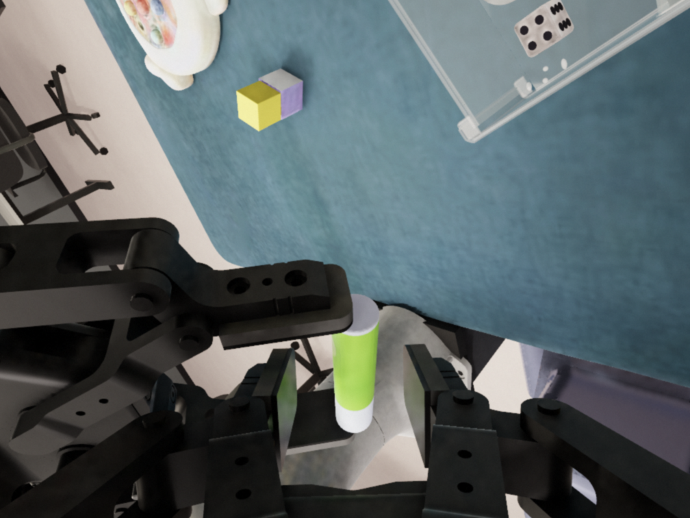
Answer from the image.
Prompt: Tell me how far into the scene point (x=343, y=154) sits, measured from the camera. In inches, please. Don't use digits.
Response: twenty-one inches

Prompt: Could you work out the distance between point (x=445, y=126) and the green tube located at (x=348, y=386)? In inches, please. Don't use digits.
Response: thirteen inches

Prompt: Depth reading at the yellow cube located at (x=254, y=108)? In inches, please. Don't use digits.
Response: nineteen inches

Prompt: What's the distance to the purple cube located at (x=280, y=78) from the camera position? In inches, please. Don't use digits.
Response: twenty inches

